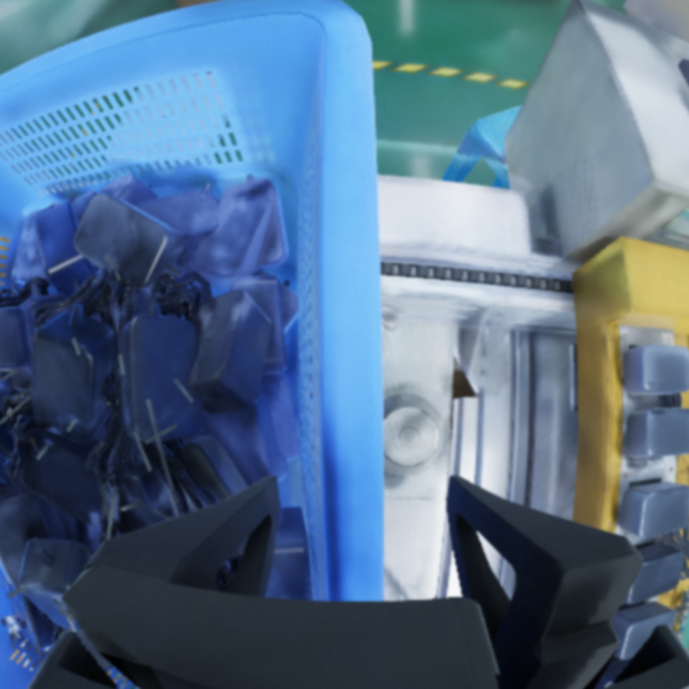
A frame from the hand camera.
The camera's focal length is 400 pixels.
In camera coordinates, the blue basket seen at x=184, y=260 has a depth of 233 millimeters.
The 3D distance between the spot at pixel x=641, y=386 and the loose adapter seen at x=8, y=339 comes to 434 millimeters.
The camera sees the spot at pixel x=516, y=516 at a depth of 83 millimeters.
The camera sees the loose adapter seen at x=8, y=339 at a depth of 184 millimeters.
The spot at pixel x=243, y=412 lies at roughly 206 millimeters from the camera.
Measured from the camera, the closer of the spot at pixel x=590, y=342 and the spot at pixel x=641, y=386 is the spot at pixel x=641, y=386.
